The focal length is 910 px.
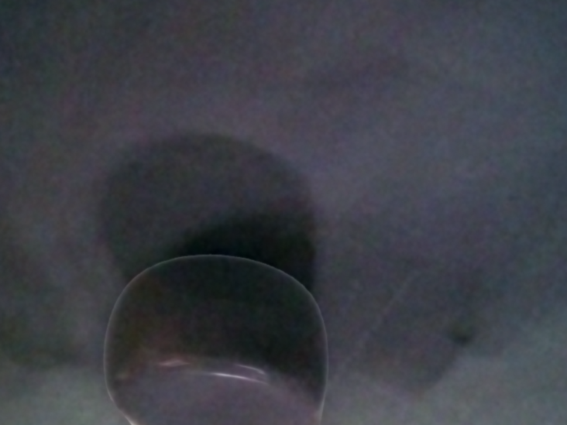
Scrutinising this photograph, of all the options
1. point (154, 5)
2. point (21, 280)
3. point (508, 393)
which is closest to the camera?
point (154, 5)

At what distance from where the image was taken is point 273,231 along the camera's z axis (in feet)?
0.243

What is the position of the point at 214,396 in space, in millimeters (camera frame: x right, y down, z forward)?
(-5, 14, 67)

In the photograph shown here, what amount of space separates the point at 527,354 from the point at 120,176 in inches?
1.85

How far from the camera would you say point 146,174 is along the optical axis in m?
0.068

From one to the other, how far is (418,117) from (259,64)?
12 millimetres

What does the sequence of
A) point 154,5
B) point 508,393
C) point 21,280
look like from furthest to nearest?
1. point 508,393
2. point 21,280
3. point 154,5

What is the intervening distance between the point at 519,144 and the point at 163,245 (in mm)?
29

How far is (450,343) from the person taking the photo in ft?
0.293

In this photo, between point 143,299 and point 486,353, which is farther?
point 486,353

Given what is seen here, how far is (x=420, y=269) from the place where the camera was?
0.079m

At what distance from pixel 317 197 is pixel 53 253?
0.074 feet

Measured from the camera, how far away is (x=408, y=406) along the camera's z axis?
100 millimetres

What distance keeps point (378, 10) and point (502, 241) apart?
0.091ft

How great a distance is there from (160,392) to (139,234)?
0.045 ft

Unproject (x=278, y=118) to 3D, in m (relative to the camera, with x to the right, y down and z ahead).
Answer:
(0.000, -0.007, 0.064)

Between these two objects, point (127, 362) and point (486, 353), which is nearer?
point (127, 362)

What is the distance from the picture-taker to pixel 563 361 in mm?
93

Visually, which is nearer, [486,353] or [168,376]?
[168,376]

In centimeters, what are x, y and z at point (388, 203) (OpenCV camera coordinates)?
(0.8, -0.1, 7.2)

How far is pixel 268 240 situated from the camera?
0.075 metres

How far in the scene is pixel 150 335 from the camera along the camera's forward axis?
0.065 m

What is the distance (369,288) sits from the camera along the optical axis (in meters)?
0.081
